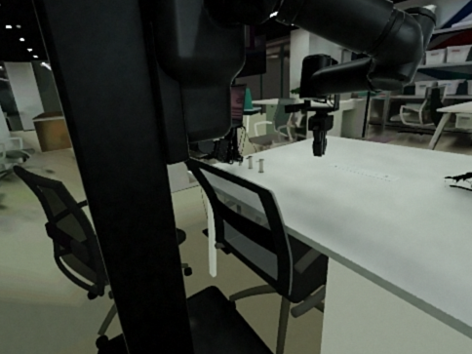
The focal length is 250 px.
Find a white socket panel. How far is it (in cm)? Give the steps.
Pixel: (390, 177)
Edges: (332, 163), (395, 179)
Span in the image = √((395 − 332)² + (179 − 163)²) = 65 px
True span ≈ 28.1 cm
Depth = focal length × true span / span in the image = 250 × 28.1 / 65 = 108.1 cm
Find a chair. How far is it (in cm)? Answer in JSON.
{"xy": [274, 259], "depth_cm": 91.0}
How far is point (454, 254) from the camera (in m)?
0.590
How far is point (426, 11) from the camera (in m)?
0.434
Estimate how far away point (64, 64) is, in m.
0.424
